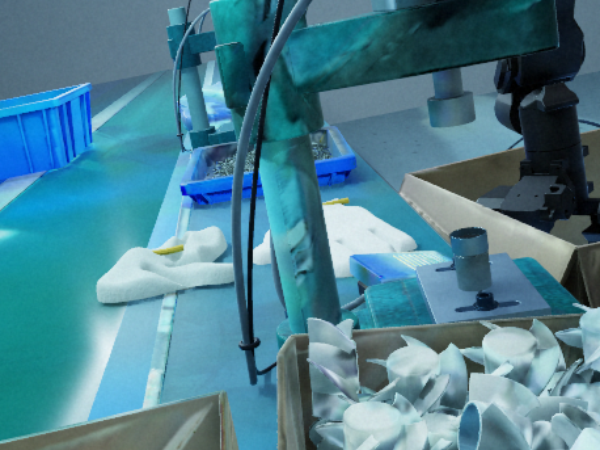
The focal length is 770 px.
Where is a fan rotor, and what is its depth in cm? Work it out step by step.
Position in the image: (336, 366)
Opposite edges: (329, 322), (337, 421)
Apparent size = √((337 − 329)² + (421 − 322)²) = 99 px
Actual size ≈ 4.4 cm
Distance from the camera = focal length × actual size ÷ apparent size = 770 × 4.4 ÷ 99 = 34.2 cm
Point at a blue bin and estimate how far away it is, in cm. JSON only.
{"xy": [15, 152], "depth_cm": 164.2}
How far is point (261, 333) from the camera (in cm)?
59.5
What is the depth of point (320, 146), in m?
1.270
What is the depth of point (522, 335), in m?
0.348
